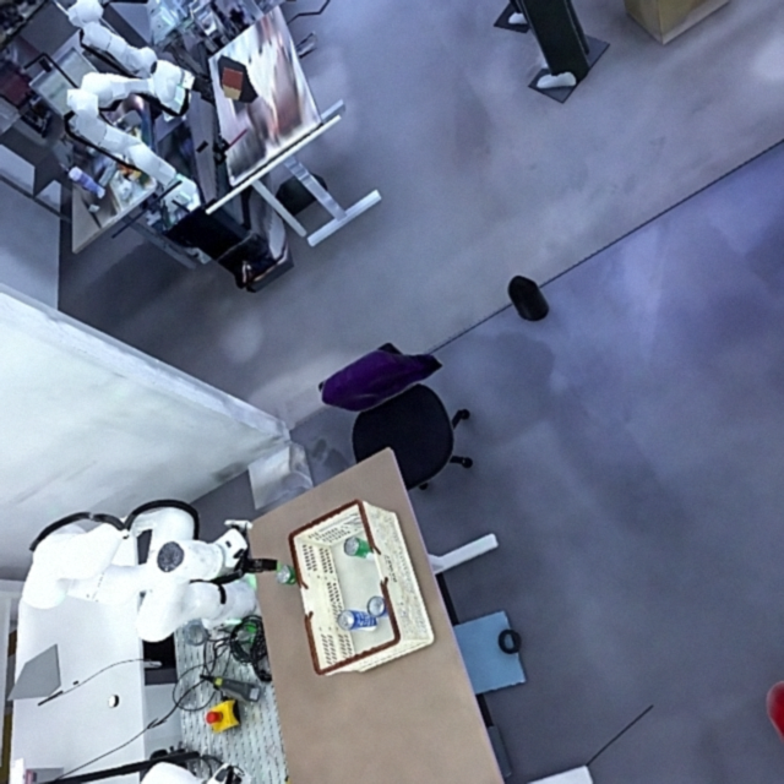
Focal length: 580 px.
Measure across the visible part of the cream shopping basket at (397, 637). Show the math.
Physical size ≈ 44.0 cm
Edge pixels: (329, 512), (377, 664)
Apparent size = √((377 − 329)² + (664 − 512)²) = 159 px
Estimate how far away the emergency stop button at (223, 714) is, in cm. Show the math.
Physical size ≈ 9.8 cm
Edge pixels: (210, 723), (237, 706)
Apparent size = √((237 − 210)² + (723 − 706)²) = 32 px
Depth = focal length × physical size / apparent size = 580 × 9.8 / 32 = 177.6 cm
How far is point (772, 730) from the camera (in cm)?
181.0
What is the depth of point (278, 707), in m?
1.69
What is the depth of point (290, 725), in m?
1.65
